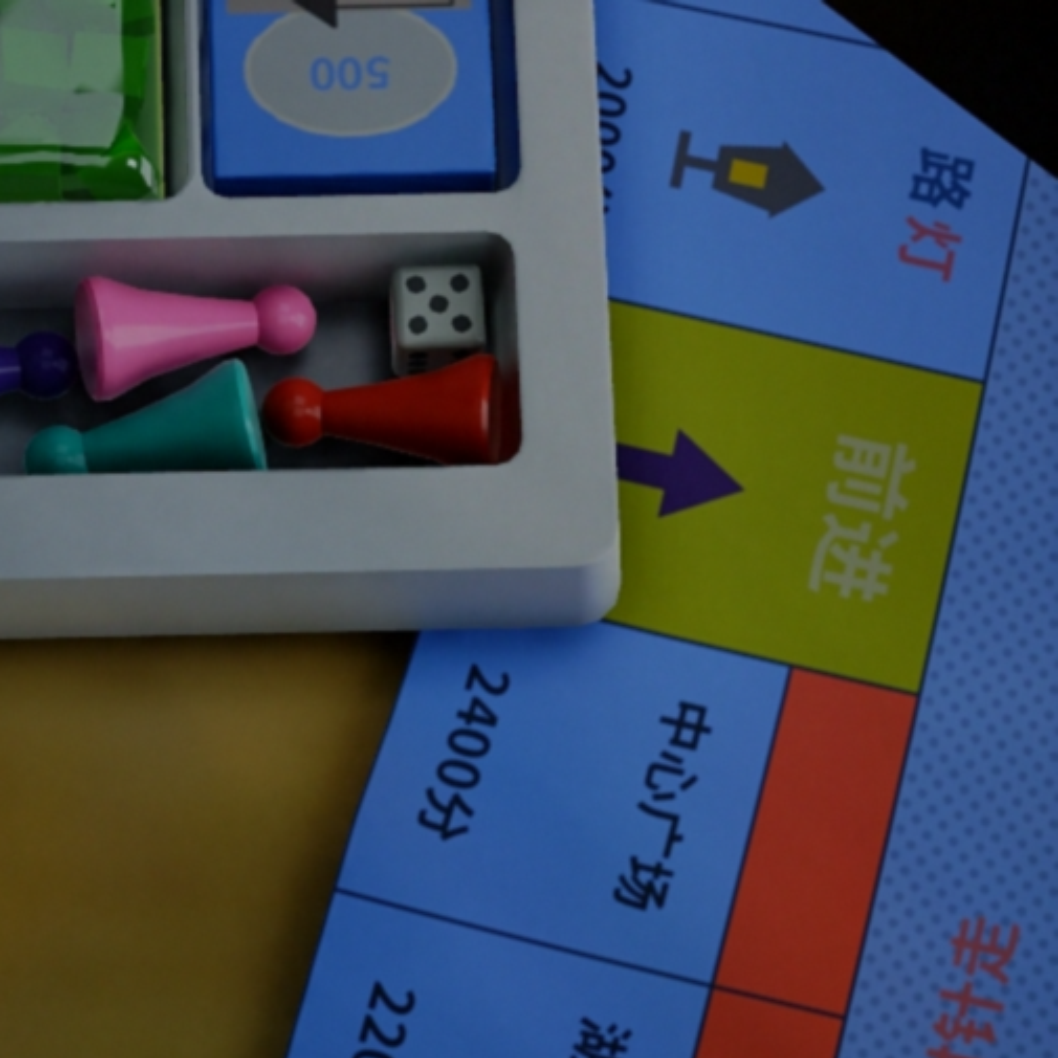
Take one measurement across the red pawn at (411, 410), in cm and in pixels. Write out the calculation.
Actual span ≈ 2.6 cm
Edge pixels: (260, 410), (500, 410)
Span in the image = 500 − 260 = 240 px
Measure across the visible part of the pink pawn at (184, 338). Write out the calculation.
Actual span ≈ 2.6 cm
Edge pixels: (75, 338), (310, 338)
Span in the image = 310 − 75 = 235 px
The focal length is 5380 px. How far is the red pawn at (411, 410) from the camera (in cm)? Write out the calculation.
Depth = focal length × actual span ÷ span in the image = 5380 × 2.6 ÷ 240 = 58.3 cm
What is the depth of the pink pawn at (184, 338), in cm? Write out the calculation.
Depth = focal length × actual span ÷ span in the image = 5380 × 2.6 ÷ 235 = 59.5 cm
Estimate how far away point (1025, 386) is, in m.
0.602
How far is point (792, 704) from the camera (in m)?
0.589
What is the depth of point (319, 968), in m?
0.578
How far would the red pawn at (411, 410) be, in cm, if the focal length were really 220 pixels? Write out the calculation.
Depth = focal length × actual span ÷ span in the image = 220 × 2.6 ÷ 240 = 2.4 cm
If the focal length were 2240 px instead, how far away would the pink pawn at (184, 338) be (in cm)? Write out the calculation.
Depth = focal length × actual span ÷ span in the image = 2240 × 2.6 ÷ 235 = 24.8 cm
